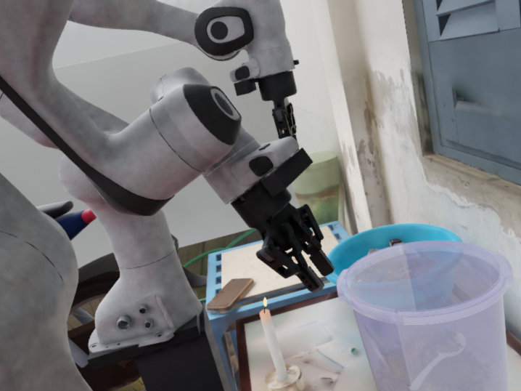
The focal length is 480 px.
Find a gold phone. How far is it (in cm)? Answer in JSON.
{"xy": [236, 284], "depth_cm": 138.1}
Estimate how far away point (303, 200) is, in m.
1.897
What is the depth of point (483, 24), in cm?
71.7
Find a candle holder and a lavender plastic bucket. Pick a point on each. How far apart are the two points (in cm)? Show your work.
Candle holder: at (283, 386), depth ≈ 69.2 cm
Lavender plastic bucket: at (400, 288), depth ≈ 70.7 cm
Difference across the image ≈ 21.7 cm
Depth difference = 70.7 - 69.2 = 1.5 cm
Distance = sqrt(difference across the image^2 + depth difference^2) = sqrt(21.7^2 + 1.5^2) = 21.8 cm
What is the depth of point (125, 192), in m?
0.544
